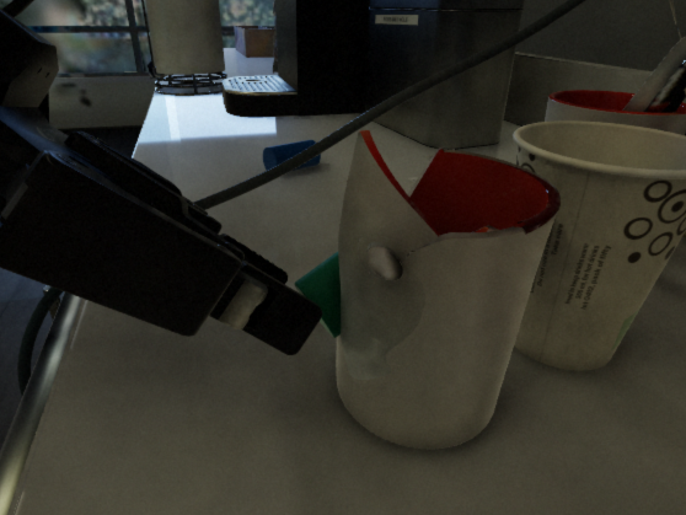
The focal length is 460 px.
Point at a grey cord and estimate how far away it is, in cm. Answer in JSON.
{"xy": [370, 114], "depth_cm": 34.4}
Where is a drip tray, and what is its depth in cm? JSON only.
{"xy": [268, 103], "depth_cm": 76.9}
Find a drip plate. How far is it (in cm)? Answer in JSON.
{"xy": [230, 85], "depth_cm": 82.0}
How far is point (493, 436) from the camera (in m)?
0.204
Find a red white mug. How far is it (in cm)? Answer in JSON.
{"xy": [473, 288], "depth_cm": 15.4}
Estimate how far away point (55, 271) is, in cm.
10.7
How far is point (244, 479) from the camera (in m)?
0.185
